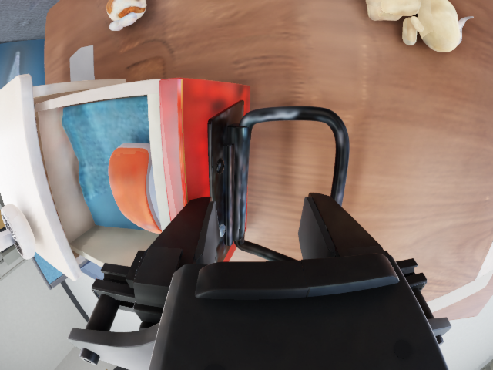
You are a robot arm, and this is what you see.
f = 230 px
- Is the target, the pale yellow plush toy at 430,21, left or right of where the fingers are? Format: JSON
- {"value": "right"}
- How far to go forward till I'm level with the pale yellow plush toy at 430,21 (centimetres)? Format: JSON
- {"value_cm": 3.4}
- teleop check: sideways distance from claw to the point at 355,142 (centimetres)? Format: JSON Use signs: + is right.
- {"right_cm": 6.7}
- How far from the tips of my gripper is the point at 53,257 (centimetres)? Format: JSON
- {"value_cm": 17.1}
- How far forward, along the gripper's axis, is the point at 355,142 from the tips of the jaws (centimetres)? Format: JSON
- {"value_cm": 5.7}
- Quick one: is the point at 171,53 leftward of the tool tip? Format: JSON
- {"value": true}
